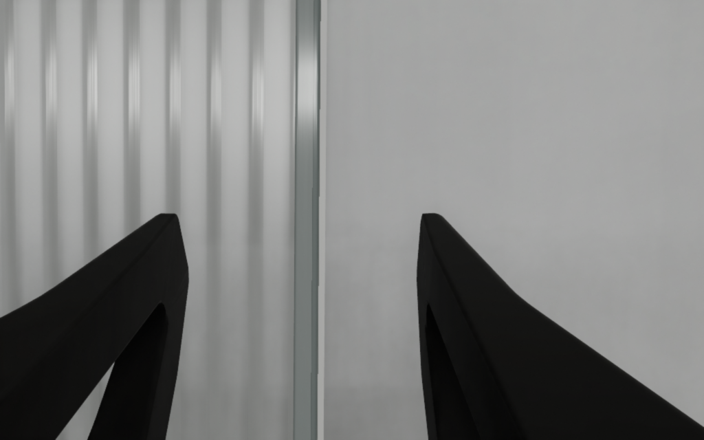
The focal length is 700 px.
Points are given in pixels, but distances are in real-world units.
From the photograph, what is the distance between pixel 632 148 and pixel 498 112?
3.4 cm

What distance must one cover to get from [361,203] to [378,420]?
2.14 inches

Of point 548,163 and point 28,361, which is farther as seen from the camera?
point 548,163

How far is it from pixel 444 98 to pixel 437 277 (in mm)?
89

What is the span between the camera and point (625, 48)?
0.171 metres

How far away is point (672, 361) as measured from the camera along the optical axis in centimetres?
17.4

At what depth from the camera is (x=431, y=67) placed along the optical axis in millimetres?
172

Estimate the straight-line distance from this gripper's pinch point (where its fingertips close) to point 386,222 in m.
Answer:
0.060

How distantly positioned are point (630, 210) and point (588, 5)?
5.1 centimetres

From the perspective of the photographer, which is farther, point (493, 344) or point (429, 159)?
point (429, 159)

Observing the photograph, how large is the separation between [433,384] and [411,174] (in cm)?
8.0

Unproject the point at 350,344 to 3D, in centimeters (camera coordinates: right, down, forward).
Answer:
(0.0, 3.1, 17.5)

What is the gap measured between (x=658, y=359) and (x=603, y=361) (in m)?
0.123

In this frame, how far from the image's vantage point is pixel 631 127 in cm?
17.2

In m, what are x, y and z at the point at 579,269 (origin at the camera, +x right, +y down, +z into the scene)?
(0.056, 0.012, 0.174)

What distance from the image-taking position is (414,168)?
0.567 ft

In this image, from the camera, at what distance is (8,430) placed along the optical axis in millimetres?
61

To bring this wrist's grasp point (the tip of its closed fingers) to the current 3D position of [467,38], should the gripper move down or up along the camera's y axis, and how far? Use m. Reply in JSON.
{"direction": "up", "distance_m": 0.048}

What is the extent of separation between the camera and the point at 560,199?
0.567 ft

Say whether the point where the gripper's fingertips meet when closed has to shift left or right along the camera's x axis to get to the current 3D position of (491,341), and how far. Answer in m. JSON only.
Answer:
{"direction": "right", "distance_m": 0.022}

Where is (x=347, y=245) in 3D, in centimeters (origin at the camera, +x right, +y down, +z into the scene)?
(-0.1, 0.6, 17.4)

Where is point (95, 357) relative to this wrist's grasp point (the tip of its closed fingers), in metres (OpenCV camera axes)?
(-0.020, 0.012, -0.037)

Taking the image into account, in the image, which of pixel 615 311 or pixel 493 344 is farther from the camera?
pixel 615 311

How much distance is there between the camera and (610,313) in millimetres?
174

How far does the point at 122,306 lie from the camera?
87 millimetres
